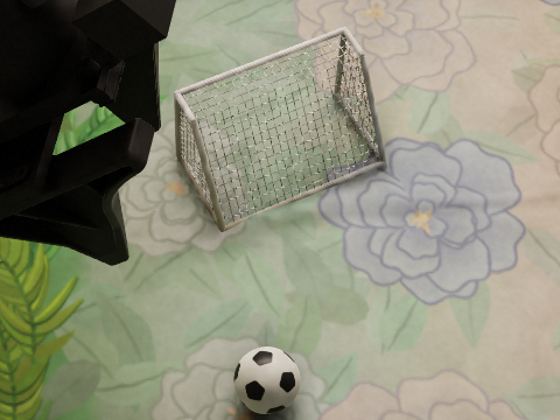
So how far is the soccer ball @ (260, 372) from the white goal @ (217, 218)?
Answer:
0.115 m
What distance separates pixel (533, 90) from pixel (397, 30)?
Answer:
0.095 m
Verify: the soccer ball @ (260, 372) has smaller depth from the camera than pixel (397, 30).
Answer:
Yep
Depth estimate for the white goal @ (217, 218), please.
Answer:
0.794 m
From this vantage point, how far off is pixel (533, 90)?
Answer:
0.868 m
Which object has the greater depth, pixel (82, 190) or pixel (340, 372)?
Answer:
Pixel (340, 372)
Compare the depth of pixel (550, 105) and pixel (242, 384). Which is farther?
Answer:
Pixel (550, 105)
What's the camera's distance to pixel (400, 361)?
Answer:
0.761 m
